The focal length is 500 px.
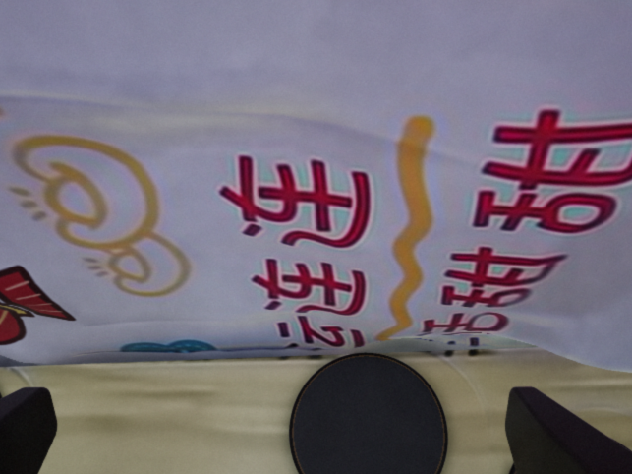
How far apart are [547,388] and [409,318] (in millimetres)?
137

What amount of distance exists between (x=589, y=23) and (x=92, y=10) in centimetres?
13.6

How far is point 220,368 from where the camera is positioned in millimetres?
383

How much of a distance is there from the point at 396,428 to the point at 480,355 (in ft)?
0.287

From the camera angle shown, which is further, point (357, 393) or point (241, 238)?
point (357, 393)

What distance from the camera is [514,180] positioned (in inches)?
7.48

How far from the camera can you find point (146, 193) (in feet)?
0.768

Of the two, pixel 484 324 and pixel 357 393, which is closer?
pixel 484 324

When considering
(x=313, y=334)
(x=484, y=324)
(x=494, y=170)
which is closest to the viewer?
(x=494, y=170)

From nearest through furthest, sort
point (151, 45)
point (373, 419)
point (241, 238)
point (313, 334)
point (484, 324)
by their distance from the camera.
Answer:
point (151, 45) → point (241, 238) → point (484, 324) → point (373, 419) → point (313, 334)

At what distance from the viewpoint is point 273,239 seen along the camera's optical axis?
0.258 meters

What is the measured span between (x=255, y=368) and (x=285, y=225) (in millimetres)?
179

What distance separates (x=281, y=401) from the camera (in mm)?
368

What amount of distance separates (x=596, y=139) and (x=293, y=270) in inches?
6.91

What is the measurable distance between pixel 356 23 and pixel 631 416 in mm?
354

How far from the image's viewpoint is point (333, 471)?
0.335 m

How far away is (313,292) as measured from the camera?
0.306 meters

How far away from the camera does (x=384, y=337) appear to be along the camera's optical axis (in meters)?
0.372

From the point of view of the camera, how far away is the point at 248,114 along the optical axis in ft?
0.594

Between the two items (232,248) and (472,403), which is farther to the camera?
(472,403)

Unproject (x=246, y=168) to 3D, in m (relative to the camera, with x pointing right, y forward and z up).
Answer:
(-0.030, 0.221, 0.030)

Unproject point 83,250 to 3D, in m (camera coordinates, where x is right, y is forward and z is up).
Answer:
(-0.121, 0.265, -0.007)

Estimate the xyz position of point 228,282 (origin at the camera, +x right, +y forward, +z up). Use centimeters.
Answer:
(-5.3, 30.4, -2.8)
